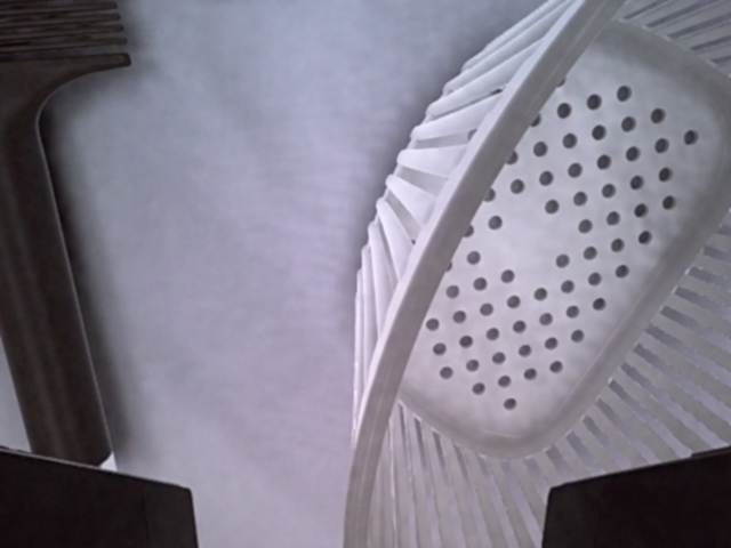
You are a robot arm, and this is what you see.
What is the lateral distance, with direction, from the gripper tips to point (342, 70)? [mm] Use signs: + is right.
-6
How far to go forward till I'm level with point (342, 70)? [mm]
81
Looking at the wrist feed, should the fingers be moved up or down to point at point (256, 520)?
down
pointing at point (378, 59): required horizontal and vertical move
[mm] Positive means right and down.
[+3, -64]
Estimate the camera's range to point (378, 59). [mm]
136
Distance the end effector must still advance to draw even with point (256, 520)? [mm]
79
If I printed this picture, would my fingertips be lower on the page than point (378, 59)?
yes
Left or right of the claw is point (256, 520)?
left
